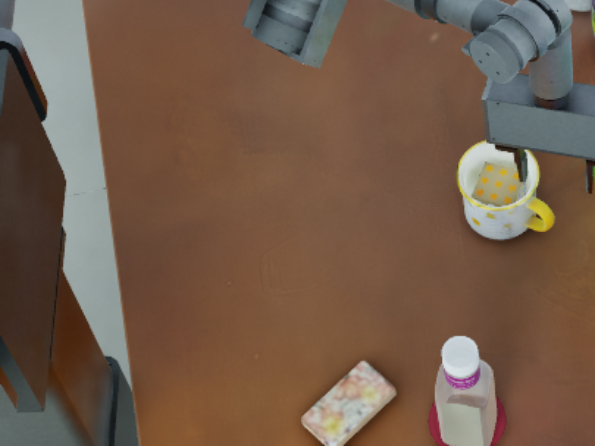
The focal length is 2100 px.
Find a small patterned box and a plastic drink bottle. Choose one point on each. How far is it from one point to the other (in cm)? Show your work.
Small patterned box: at (334, 414), depth: about 243.4 cm
Plastic drink bottle: at (476, 415), depth: about 232.9 cm
Difference across the image: about 16.5 cm
Depth difference = 243.4 - 232.9 = 10.5 cm
Distance = sqrt(difference across the image^2 + depth difference^2) = sqrt(16.5^2 + 10.5^2) = 19.6 cm
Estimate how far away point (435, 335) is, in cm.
250.0
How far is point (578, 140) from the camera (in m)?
2.344
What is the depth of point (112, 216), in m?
2.604
